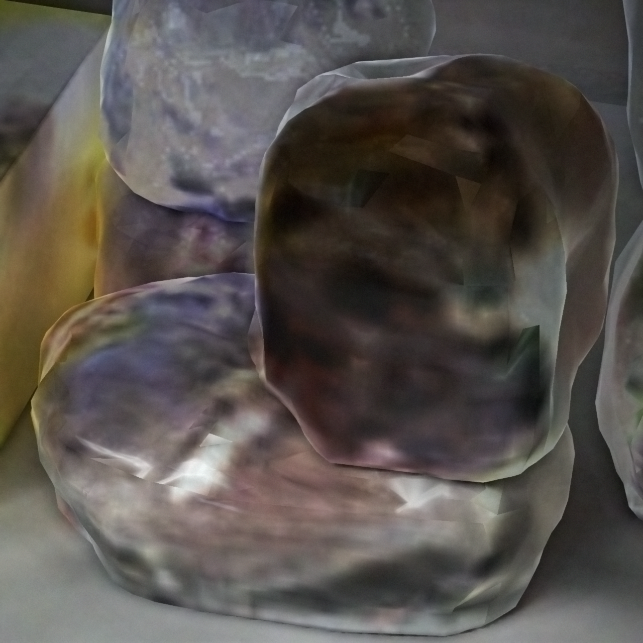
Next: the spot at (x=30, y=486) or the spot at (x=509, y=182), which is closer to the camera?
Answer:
Looks like the spot at (x=509, y=182).
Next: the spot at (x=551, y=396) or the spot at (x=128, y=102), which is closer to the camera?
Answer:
Looks like the spot at (x=551, y=396).
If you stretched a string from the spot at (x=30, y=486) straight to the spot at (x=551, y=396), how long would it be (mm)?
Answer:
Approximately 150 mm.
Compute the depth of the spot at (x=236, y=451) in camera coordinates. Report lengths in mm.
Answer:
482 mm from the camera.
